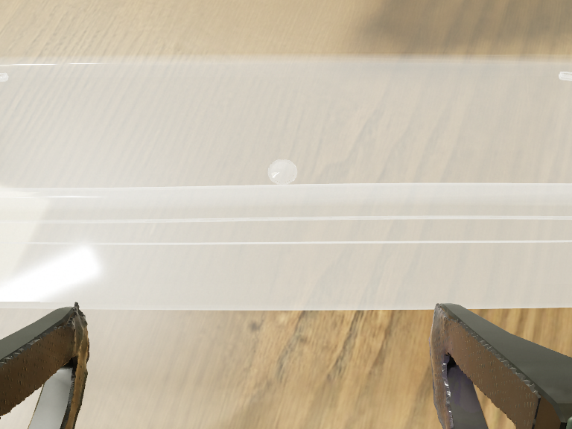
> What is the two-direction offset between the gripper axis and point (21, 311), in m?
The sideways and vertical offset from the gripper's axis to point (21, 311) is 0.088 meters to the left and 0.031 meters down.
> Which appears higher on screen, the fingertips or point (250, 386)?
The fingertips are higher in the 2D image.
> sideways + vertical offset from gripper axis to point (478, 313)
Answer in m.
To center point (478, 313) on the tool axis, the gripper moves 0.076 meters to the right and 0.031 meters down.
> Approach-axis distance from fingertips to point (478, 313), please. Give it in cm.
Around 4.9 centimeters forward.
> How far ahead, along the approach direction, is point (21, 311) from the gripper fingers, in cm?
Around 5.1 centimeters to go.
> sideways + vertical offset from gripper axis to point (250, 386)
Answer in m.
Move 0.005 meters to the left and 0.047 meters down.
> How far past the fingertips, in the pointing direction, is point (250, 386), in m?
Approx. 0.029 meters.
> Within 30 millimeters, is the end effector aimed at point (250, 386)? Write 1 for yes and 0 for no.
0
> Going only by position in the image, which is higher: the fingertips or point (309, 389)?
The fingertips are higher in the image.
